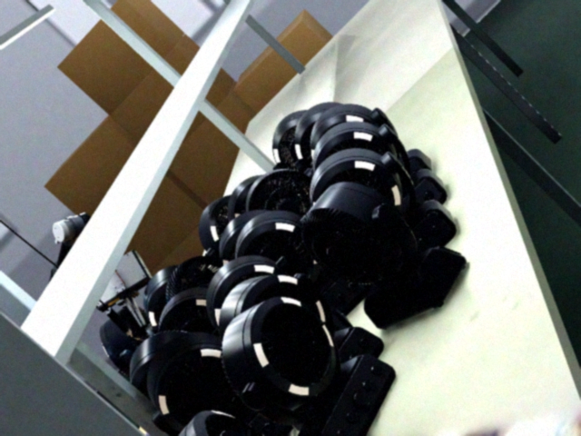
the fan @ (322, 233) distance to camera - 212 centimetres
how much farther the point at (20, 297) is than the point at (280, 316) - 33 centimetres
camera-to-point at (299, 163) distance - 302 centimetres
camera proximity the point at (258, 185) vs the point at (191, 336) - the point at (191, 336)
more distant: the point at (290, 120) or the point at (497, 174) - the point at (290, 120)
